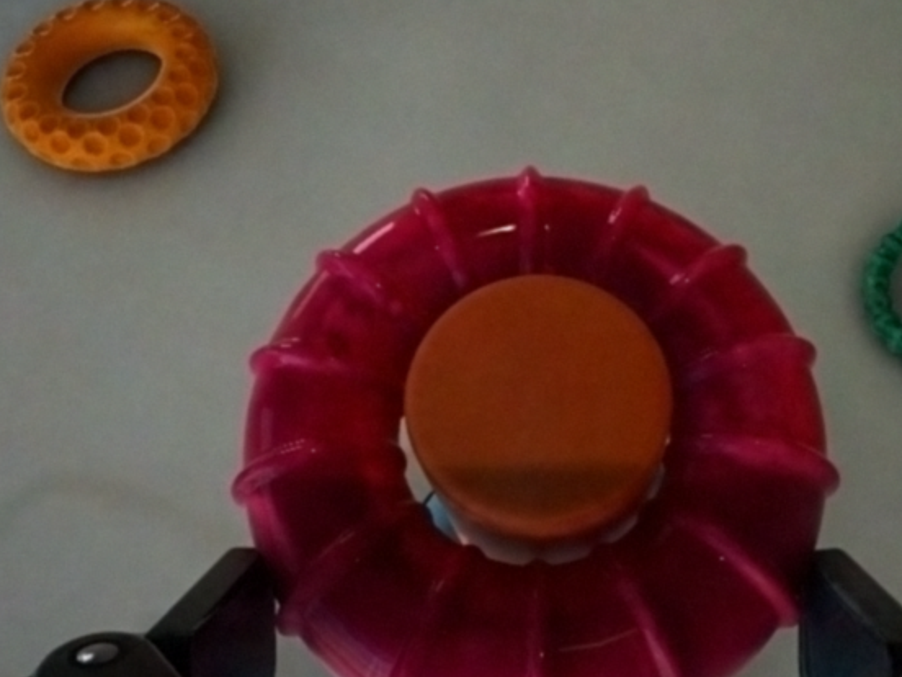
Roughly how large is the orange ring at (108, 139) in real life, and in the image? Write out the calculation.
Real size ~ 8.8 cm
Opposite edges: (5, 120), (212, 46)
Apparent size = sqrt((212 - 5)**2 + (120 - 46)**2) = 220 px
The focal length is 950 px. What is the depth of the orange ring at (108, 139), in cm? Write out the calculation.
Distance from the camera = focal length * real size / apparent size = 950 * 8.8 / 220 = 38.0 cm
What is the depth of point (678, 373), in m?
0.151
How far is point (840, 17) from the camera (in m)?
0.436
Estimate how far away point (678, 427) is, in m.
0.150
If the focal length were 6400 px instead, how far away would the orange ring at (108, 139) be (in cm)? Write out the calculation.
Distance from the camera = focal length * real size / apparent size = 6400 * 8.8 / 220 = 256.0 cm
